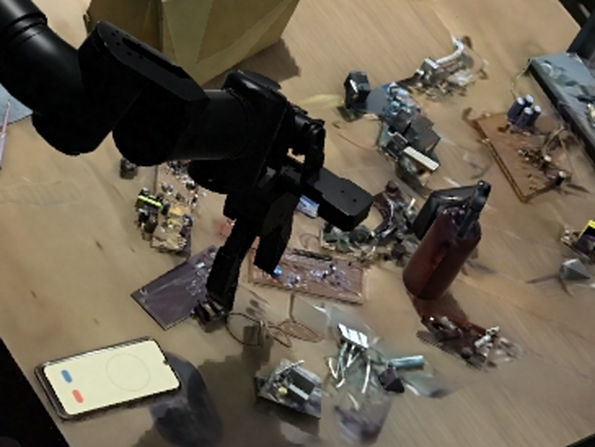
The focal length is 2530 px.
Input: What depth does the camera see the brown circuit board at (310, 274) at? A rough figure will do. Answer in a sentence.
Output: I'd say 316 cm.
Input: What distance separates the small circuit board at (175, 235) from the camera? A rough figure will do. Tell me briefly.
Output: Maybe 312 cm.
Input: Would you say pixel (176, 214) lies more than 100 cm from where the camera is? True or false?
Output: true
